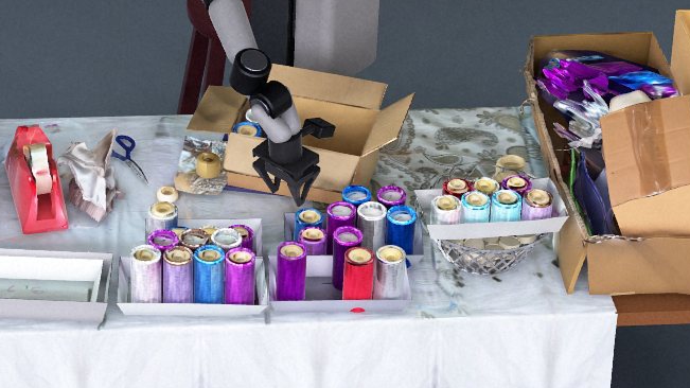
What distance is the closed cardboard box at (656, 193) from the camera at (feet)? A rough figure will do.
It's roughly 14 feet from the lens.

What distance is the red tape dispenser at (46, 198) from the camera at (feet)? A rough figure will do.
It's roughly 14 feet from the lens.

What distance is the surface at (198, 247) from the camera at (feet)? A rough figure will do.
It's roughly 14 feet from the lens.

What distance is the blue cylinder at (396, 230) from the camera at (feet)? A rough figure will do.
It's roughly 14 feet from the lens.

